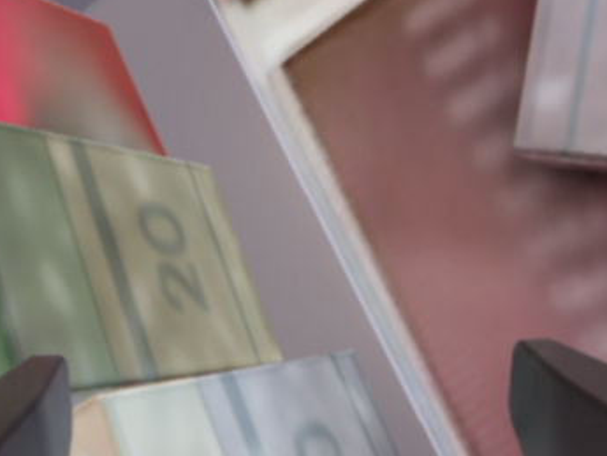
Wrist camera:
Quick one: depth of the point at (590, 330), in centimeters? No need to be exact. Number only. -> 20
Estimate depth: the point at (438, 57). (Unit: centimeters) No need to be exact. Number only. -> 22
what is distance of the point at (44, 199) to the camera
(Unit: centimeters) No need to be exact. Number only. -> 17
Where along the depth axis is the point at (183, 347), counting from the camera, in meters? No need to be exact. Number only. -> 0.19
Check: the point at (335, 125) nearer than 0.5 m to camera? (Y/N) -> Y.
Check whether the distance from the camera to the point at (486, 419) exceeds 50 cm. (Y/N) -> N.
